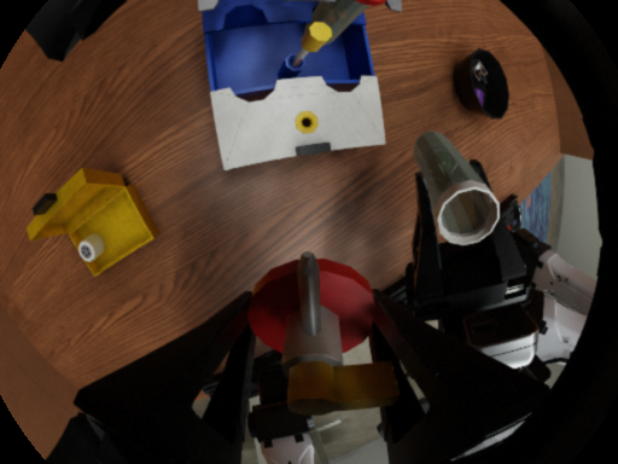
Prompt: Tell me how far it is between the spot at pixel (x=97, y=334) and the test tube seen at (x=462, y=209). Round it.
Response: 21 inches

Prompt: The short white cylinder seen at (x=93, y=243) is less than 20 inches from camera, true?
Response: yes

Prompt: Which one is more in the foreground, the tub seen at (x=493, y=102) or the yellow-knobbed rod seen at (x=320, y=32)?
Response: the yellow-knobbed rod

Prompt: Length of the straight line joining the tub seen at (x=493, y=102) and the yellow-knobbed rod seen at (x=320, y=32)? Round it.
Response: 15 inches

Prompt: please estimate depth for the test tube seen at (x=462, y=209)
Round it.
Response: 6 inches

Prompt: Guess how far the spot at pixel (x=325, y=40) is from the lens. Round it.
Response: 5 inches

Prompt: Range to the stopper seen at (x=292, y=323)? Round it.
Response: 3 inches

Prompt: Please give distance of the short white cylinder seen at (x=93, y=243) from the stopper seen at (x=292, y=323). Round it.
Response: 12 inches

